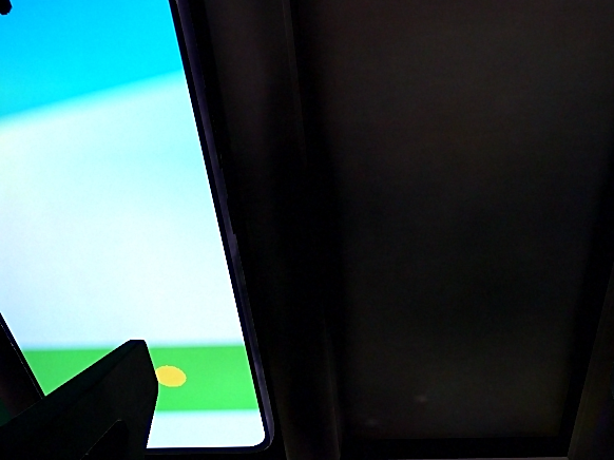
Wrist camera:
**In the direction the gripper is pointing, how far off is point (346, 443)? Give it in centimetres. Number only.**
5.3

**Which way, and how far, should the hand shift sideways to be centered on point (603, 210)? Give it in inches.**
right: 2.5

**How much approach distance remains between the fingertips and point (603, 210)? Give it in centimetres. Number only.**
5.2

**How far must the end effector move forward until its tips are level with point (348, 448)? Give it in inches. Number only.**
2.0

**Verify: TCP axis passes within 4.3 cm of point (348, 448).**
nope

